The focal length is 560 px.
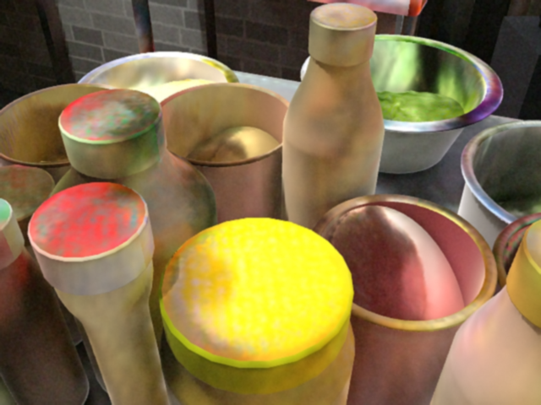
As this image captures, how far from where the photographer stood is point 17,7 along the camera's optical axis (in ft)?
6.400

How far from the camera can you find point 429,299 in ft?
1.100

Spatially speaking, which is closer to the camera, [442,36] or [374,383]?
[374,383]

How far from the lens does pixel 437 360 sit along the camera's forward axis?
0.981 ft

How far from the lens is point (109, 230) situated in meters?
0.222

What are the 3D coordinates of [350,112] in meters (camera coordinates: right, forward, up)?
(0.046, 0.317, 0.051)

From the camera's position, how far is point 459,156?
1.893 ft

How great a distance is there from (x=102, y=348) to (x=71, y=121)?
108 millimetres

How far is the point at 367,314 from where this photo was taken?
273mm

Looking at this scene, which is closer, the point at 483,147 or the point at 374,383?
the point at 374,383

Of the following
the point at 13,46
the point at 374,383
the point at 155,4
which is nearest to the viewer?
the point at 374,383

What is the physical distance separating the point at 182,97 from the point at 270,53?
1298 millimetres

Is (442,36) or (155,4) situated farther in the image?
(442,36)

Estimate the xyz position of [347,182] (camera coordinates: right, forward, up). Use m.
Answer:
(0.047, 0.341, 0.012)

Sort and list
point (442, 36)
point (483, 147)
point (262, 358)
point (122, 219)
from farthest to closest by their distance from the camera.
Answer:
1. point (442, 36)
2. point (483, 147)
3. point (122, 219)
4. point (262, 358)

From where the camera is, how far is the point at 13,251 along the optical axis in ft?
0.888

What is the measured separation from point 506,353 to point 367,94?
171mm

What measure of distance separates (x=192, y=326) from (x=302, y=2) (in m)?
1.448

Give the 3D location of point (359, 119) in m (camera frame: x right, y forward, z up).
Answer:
(0.051, 0.320, 0.048)

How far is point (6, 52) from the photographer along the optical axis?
211.5 cm

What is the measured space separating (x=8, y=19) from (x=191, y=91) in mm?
1895

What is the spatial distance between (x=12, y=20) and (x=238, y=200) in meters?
1.969

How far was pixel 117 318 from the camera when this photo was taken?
24.2 cm
